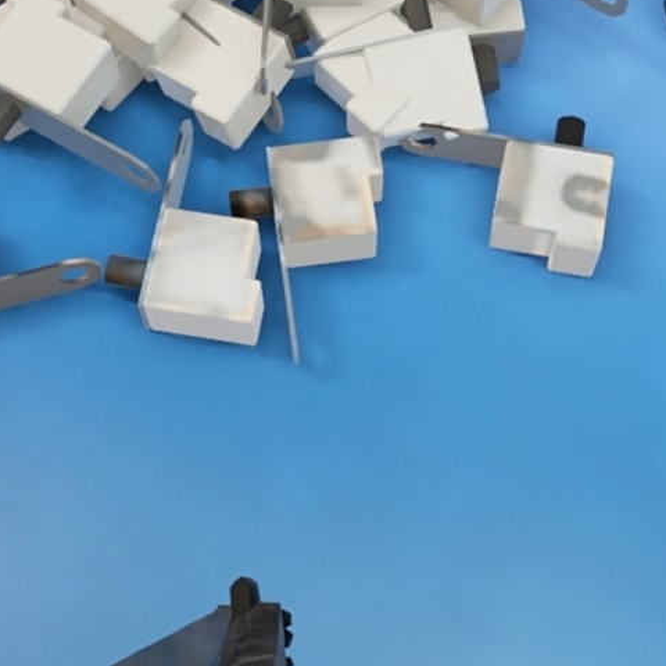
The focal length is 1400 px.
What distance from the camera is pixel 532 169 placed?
0.770 ft

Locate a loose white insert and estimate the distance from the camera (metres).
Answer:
(200, 260), 0.229 metres

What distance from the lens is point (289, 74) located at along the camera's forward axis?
24.4cm

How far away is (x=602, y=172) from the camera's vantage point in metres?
0.234

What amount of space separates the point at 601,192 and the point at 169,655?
16.1 cm

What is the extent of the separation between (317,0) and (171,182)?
0.040 metres

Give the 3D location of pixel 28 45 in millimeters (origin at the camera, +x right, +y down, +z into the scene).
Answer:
(-50, -47, 232)

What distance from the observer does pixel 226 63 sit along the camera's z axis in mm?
236

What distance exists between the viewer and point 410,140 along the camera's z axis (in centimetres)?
24.4

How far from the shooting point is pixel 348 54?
24.2 cm

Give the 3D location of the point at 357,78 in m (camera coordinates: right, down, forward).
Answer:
(0.004, -0.043, 0.240)

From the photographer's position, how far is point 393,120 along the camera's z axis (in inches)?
9.42

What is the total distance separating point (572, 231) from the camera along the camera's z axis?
0.230 metres

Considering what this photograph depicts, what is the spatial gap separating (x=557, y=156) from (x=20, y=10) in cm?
9.2
